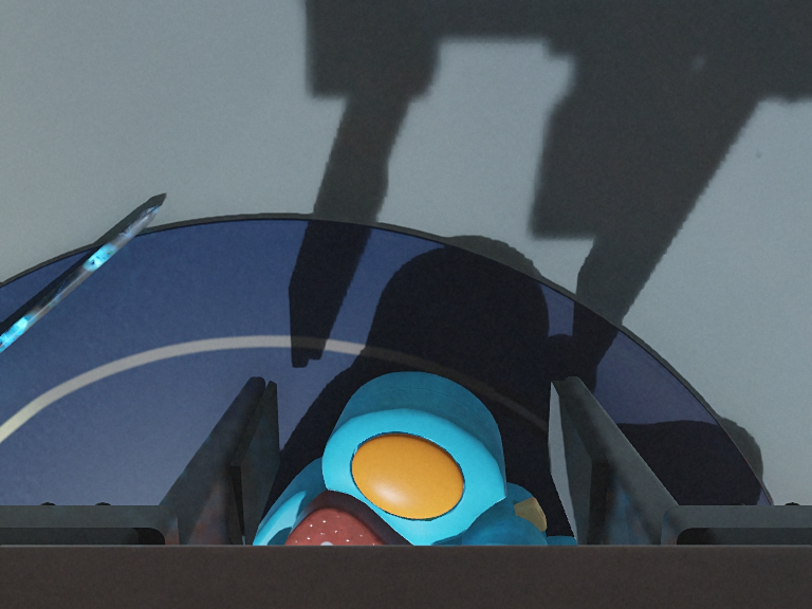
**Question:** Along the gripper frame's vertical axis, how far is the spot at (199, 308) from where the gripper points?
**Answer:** 2.3 cm up

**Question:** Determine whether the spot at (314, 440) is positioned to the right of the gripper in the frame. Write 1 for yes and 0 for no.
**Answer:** 0

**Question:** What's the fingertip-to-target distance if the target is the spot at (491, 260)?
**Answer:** around 4.4 cm

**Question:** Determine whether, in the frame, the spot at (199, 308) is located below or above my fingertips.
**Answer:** above

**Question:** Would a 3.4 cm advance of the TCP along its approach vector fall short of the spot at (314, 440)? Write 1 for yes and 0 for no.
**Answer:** 0

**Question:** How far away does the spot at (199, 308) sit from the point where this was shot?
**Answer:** around 20.2 cm

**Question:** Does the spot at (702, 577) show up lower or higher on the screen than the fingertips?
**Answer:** lower

